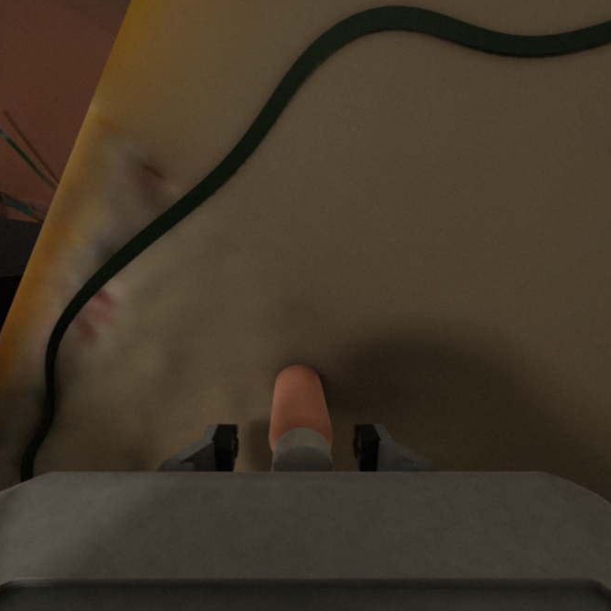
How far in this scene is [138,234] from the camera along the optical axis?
19.0cm

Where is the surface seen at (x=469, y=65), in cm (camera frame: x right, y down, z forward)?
(9.5, -14.0, 19.0)

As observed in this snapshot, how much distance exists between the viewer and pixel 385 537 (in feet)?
0.255

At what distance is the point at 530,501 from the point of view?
0.304 feet

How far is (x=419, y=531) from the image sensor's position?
0.080 metres

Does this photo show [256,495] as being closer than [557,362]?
Yes

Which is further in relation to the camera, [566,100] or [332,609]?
[566,100]

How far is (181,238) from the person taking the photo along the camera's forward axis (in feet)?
0.641

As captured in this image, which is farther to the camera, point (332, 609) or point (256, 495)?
point (256, 495)

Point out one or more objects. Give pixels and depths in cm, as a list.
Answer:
- dark green strap [585, 36]: 18.9 cm
- thin dark green strand [13, 144]: 75.4 cm

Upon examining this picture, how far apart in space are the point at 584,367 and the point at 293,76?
28.1 centimetres

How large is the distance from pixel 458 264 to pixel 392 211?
0.189 ft

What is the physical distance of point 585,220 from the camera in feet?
0.683

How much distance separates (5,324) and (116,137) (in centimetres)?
15.3

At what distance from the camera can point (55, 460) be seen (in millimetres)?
215

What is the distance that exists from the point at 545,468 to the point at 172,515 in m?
0.288

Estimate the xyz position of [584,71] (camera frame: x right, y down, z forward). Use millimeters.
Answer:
(163, -136, 194)

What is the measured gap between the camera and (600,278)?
21.5 centimetres
